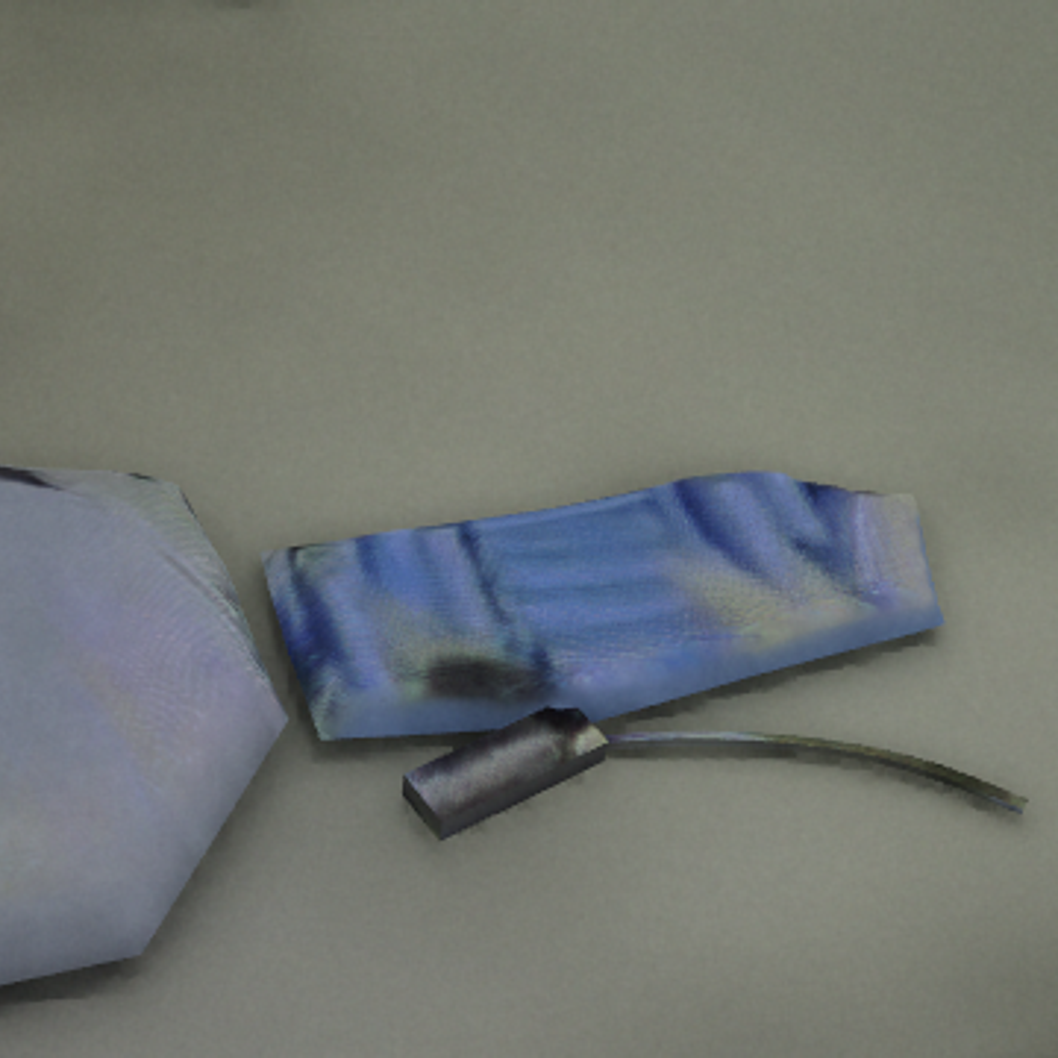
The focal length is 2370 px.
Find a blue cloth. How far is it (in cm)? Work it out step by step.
Pixel: (430, 645)
Opposite edges: (291, 660), (925, 550)
Span in pixels = √((925 − 291)² + (660 − 550)²) = 643 px
Physical span ≈ 21.8 cm
Distance = focal length × physical span / span in pixels = 2370 × 21.8 / 643 = 80.4 cm
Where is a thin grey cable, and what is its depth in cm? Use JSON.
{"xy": [786, 742], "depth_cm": 75.0}
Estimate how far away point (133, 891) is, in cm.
65.9
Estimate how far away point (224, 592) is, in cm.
73.8
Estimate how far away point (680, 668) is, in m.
0.754
